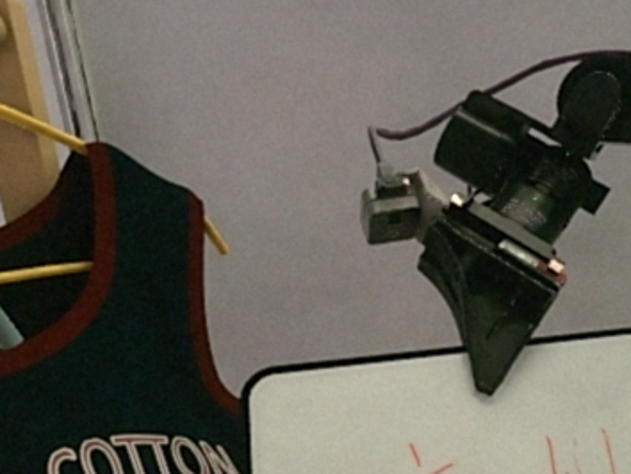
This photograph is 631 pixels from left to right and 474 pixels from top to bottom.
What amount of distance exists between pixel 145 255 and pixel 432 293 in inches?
14.07

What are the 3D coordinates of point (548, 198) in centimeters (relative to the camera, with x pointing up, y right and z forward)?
(2.7, 17.1, 38.6)

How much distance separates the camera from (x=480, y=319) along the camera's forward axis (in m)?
0.350

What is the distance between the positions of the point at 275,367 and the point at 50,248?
8.23 inches

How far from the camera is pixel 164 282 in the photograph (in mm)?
475

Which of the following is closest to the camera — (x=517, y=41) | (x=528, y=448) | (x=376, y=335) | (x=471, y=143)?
(x=528, y=448)

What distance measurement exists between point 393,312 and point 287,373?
1.249 feet

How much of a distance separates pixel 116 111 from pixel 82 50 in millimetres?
72

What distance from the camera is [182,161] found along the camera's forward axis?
74.3 cm

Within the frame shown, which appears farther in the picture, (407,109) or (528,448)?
(407,109)

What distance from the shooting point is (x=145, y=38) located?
29.08 inches

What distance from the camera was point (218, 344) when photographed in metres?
0.758

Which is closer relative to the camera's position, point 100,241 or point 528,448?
point 528,448

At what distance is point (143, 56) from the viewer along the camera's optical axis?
2.432 ft

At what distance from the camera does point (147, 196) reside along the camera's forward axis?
0.469 m

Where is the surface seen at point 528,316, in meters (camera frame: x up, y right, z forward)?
(-0.054, 0.144, 0.349)

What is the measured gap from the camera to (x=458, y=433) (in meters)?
0.311

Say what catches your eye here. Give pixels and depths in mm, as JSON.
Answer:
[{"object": "gray clothes hanger", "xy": [9, 335], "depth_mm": 246}]
